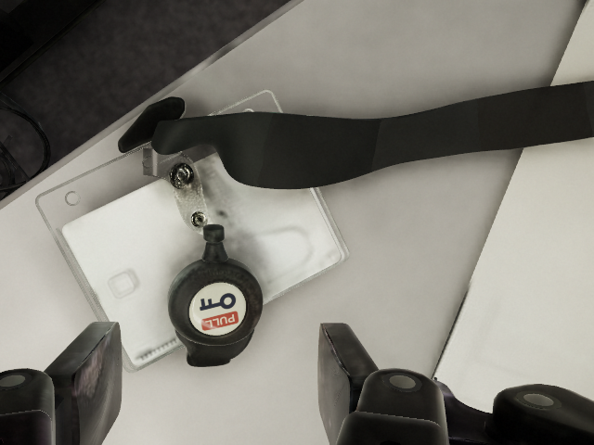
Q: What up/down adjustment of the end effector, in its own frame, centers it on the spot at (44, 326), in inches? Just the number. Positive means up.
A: -0.4
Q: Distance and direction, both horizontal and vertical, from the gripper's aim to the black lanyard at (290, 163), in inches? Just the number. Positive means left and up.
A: (-0.9, +1.9)
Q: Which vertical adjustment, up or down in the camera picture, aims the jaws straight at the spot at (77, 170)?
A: up
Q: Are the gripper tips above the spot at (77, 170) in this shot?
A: no
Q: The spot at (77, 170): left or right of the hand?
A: left
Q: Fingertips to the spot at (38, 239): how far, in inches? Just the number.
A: 3.8
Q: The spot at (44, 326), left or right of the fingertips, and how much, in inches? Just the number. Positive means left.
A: +2.6
